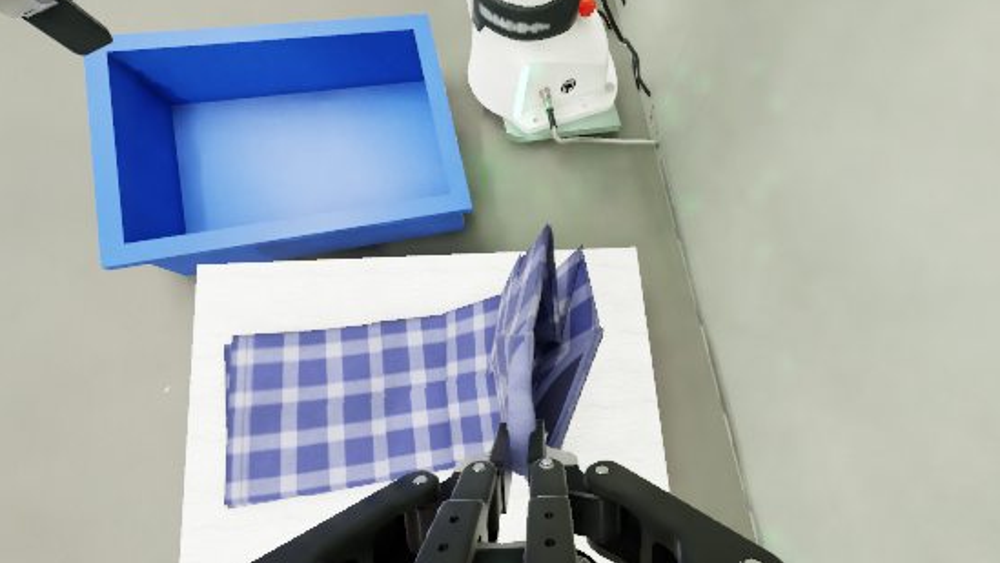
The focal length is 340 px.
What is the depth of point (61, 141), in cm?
43.1
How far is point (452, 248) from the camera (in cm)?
47.5
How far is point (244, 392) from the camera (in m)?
0.32
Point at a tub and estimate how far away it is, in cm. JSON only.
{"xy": [232, 164], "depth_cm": 44.9}
